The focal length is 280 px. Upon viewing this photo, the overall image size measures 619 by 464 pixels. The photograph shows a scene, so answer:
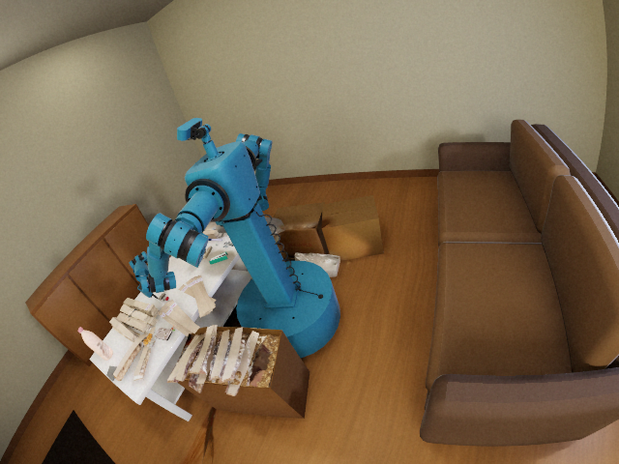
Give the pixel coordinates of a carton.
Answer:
(347, 232)

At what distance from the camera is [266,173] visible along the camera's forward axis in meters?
1.485

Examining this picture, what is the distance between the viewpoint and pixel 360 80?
223.3 centimetres

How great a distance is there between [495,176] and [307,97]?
184.6 cm

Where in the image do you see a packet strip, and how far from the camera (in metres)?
(191,351), 1.097 metres

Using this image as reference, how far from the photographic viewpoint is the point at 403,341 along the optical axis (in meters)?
1.354

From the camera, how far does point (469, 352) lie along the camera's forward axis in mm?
843

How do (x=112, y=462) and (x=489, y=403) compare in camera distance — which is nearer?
(x=489, y=403)

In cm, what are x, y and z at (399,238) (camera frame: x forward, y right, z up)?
(200.9, 67.4, -4.7)

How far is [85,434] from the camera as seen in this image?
115.7 centimetres

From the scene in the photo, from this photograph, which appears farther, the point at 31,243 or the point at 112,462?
the point at 31,243

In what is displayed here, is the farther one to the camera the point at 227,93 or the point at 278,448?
the point at 227,93

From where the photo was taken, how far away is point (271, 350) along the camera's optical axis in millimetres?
1086

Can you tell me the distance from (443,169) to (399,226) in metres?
0.563

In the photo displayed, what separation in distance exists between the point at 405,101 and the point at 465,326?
2.010m

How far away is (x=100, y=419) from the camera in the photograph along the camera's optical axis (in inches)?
50.19

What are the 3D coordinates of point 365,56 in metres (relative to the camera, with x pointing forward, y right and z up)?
(2.068, 0.484, 1.528)

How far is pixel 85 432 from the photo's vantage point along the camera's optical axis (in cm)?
117.0

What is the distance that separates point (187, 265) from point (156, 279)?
0.758 m
